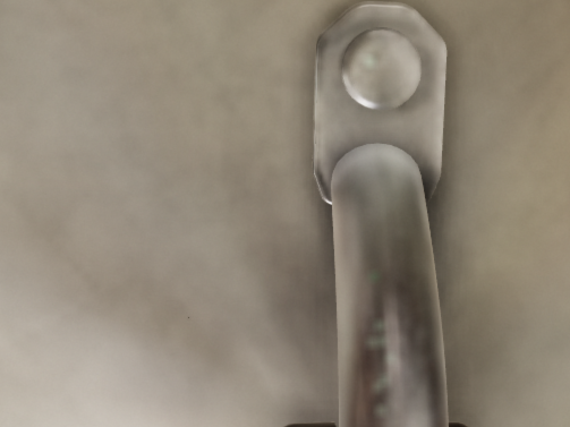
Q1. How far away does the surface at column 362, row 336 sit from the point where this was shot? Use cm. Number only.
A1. 12.7

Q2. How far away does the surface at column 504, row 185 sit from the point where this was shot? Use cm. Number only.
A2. 15.4

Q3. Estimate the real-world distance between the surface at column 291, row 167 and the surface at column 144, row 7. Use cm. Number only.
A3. 2.7

